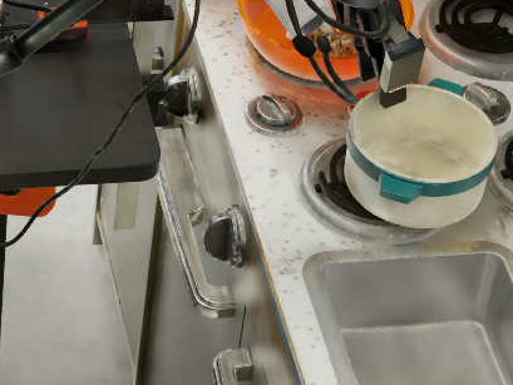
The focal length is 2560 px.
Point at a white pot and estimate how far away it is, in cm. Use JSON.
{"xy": [443, 174], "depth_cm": 218.1}
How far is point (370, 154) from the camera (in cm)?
219.4
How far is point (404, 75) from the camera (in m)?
2.102
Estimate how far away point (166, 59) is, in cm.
247.5
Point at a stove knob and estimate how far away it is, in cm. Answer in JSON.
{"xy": [270, 109], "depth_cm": 224.7}
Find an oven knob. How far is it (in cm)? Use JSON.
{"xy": [223, 225], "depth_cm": 220.1}
